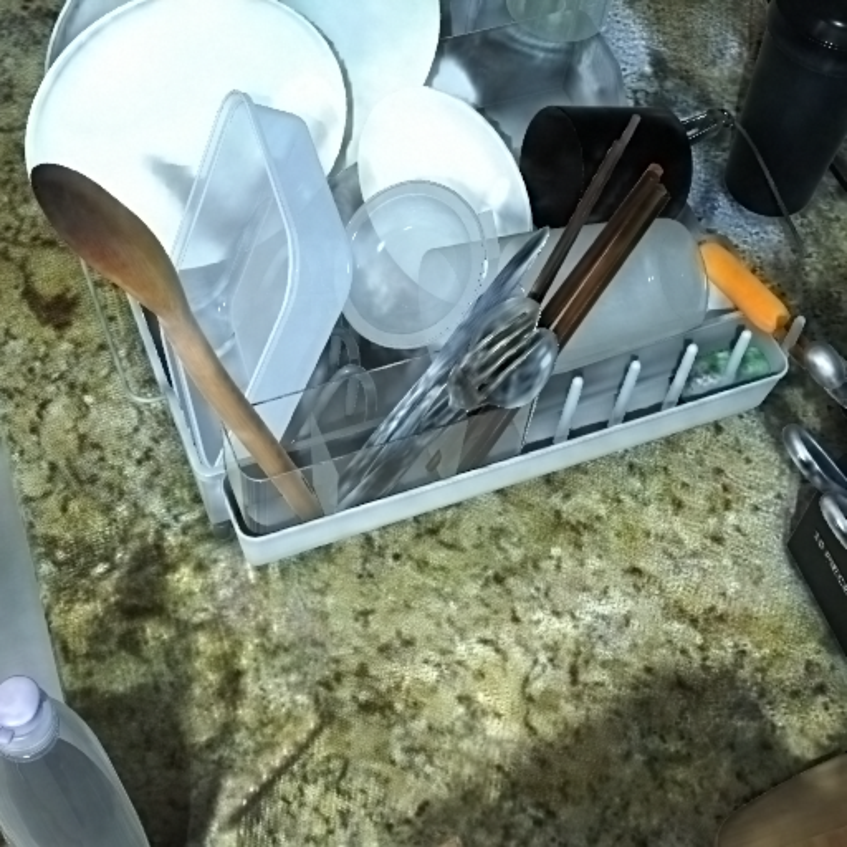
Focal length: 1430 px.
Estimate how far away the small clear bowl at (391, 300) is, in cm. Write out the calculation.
Real size ≈ 9.6 cm
Edge pixels: (370, 340), (451, 188)
Apparent size = √((451 - 370)² + (340 - 188)²) = 172 px
Distance = focal length · real size / apparent size = 1430 · 9.6 / 172 = 79.8 cm
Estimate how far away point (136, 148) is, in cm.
91.8
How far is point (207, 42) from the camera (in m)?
0.885
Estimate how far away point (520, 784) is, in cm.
86.2
